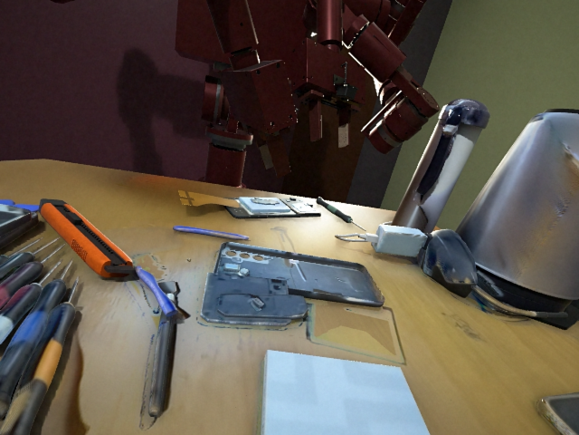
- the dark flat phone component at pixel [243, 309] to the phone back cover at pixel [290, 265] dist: 10.2 centimeters
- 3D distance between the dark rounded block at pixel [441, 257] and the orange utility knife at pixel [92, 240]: 37.9 centimeters
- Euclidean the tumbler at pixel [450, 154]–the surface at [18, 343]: 50.5 centimeters
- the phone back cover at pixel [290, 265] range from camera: 32.5 centimeters
